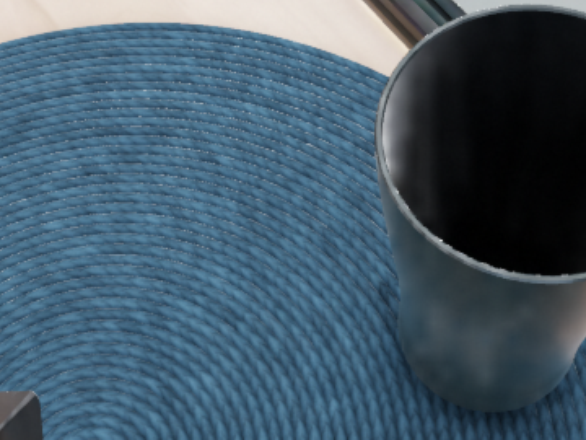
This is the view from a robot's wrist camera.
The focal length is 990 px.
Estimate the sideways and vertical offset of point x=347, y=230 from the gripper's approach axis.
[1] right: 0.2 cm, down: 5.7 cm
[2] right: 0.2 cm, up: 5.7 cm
1
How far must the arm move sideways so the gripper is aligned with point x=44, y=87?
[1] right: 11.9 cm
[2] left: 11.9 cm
2
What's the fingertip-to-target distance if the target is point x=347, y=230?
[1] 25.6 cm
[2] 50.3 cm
1
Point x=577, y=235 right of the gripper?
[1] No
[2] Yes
2
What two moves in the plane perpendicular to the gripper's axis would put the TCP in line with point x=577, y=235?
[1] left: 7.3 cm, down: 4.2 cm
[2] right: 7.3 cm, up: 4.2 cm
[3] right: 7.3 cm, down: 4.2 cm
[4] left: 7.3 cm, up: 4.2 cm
3
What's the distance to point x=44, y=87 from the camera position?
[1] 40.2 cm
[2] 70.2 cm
1
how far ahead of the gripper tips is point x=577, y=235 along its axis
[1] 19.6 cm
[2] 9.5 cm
1
